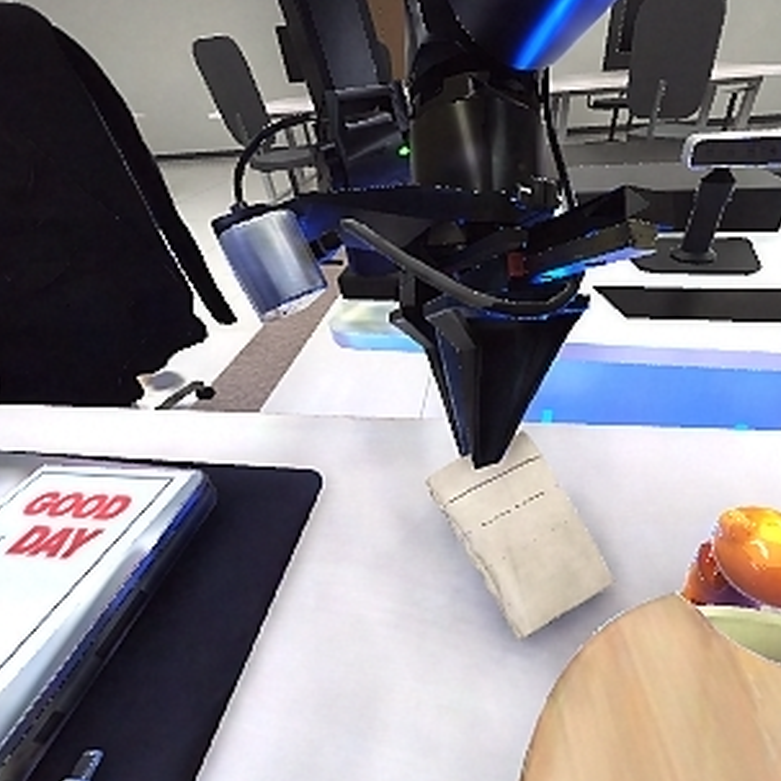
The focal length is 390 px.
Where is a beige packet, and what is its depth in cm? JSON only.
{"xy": [560, 555], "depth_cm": 15.8}
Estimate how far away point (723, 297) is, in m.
0.336
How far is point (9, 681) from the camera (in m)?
0.132
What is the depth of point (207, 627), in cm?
16.2
